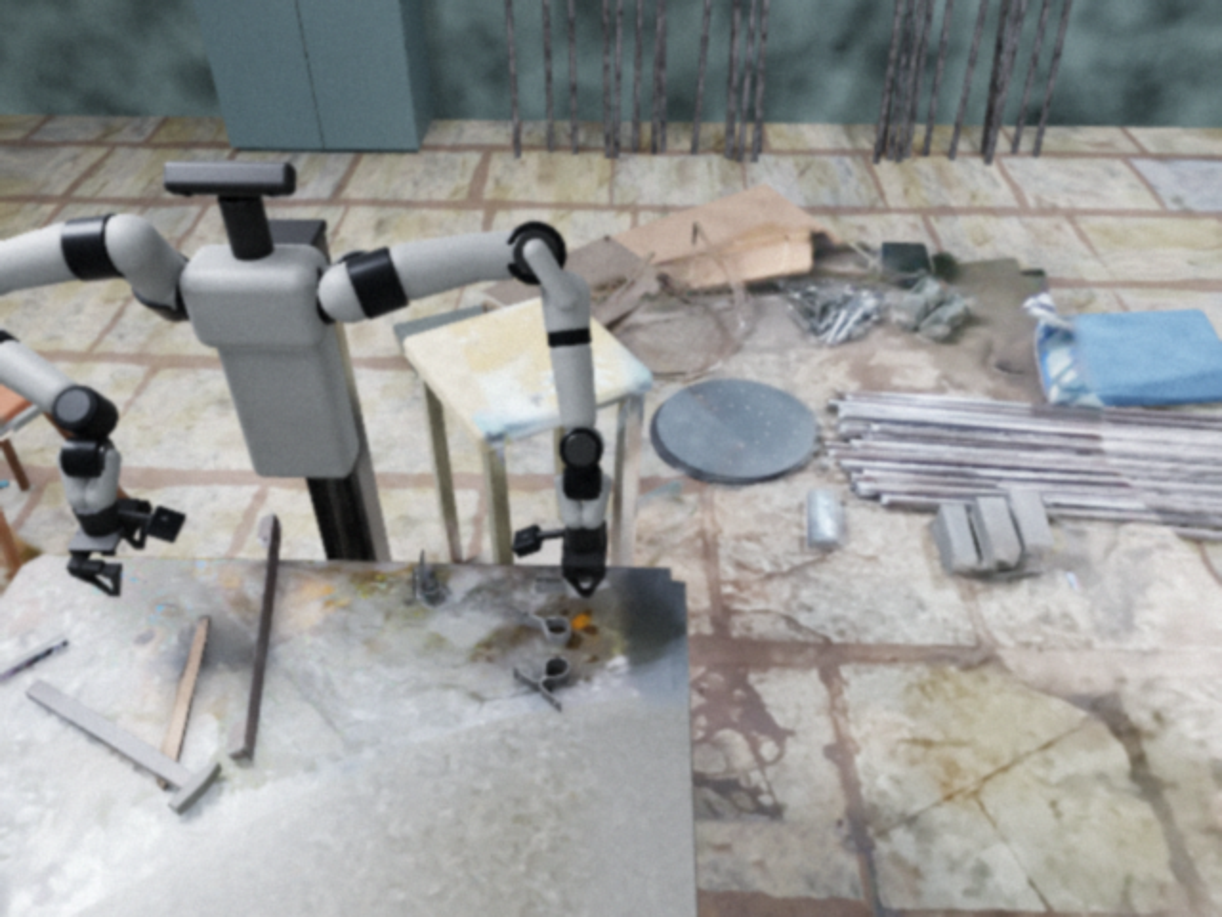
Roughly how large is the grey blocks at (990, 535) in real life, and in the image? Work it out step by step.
True size ≈ 29.7 cm
Endpoints: (941, 547), (1048, 523)
Size in the image = √((1048 - 941)² + (547 - 523)²) = 110 px
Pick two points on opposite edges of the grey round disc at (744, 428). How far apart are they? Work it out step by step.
True size ≈ 50.0 cm
Endpoints: (656, 428), (815, 428)
Size in the image = 815 - 656 = 159 px
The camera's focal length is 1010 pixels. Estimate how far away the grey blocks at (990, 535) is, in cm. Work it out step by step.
Depth = focal length × true size / size in the image = 1010 × 29.7 / 110 = 272.7 cm
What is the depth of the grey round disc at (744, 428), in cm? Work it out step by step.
Depth = focal length × true size / size in the image = 1010 × 50.0 / 159 = 317.6 cm
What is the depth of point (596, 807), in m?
1.34
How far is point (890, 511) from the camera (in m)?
2.91
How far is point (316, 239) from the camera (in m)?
1.60
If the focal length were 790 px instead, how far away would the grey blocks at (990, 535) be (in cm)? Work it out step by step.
Depth = focal length × true size / size in the image = 790 × 29.7 / 110 = 213.3 cm
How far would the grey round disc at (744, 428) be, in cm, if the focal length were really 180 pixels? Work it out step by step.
Depth = focal length × true size / size in the image = 180 × 50.0 / 159 = 56.6 cm
